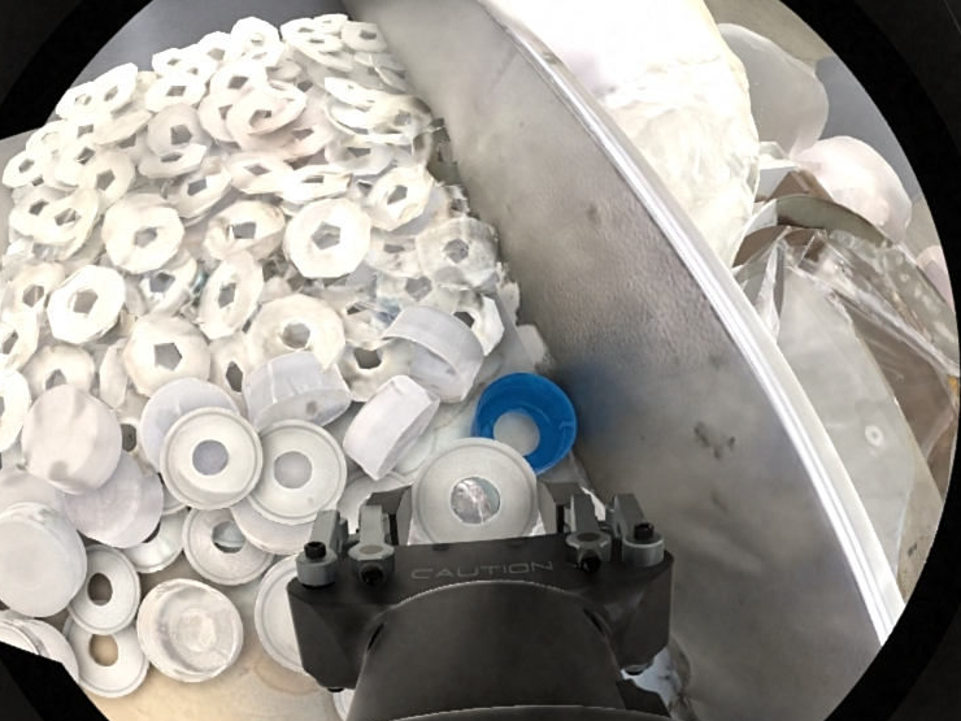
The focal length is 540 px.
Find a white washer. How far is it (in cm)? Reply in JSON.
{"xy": [457, 463], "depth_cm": 22.3}
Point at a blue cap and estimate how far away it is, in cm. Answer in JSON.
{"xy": [551, 399], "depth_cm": 31.9}
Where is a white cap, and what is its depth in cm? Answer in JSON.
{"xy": [65, 443], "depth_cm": 21.7}
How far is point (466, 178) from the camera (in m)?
0.370
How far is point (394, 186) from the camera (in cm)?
35.4
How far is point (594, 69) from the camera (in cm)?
37.5
